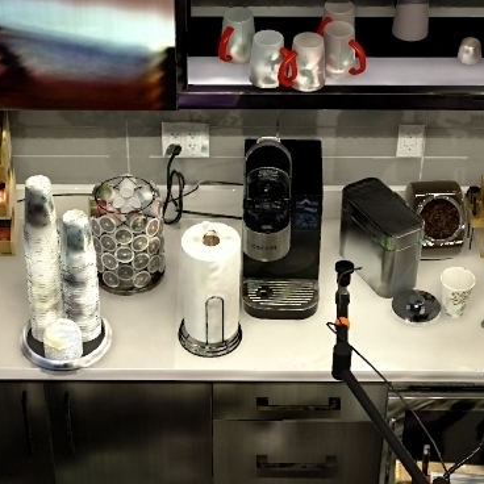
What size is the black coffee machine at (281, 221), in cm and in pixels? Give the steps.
True span ~ 36.2 cm
Opposite edges: (280, 277), (284, 139)
Apparent span = sqrt((284 - 280)**2 + (277 - 139)**2) = 138 px
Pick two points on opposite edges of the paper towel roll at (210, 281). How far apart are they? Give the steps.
True span ~ 13.8 cm
Opposite edges: (182, 281), (239, 281)
Apparent span = 239 - 182 = 57 px
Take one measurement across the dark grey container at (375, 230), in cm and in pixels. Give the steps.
True span ~ 28.7 cm
Opposite edges: (342, 195), (417, 274)
Apparent span = sqrt((417 - 342)**2 + (274 - 195)**2) = 109 px
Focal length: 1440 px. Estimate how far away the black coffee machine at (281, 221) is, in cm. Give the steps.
Depth = focal length * true span / apparent span = 1440 * 36.2 / 138 = 377.7 cm
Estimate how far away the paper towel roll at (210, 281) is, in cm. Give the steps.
Depth = focal length * true span / apparent span = 1440 * 13.8 / 57 = 348.6 cm
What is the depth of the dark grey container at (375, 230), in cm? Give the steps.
Depth = focal length * true span / apparent span = 1440 * 28.7 / 109 = 379.2 cm
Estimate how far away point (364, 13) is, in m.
3.635
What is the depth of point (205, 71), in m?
3.458
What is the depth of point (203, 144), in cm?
390.3
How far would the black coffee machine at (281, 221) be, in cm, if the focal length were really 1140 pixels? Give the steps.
Depth = focal length * true span / apparent span = 1140 * 36.2 / 138 = 299.0 cm
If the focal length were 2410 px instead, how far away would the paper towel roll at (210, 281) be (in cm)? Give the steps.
Depth = focal length * true span / apparent span = 2410 * 13.8 / 57 = 583.5 cm
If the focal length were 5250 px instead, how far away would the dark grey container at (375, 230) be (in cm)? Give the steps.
Depth = focal length * true span / apparent span = 5250 * 28.7 / 109 = 1382.3 cm
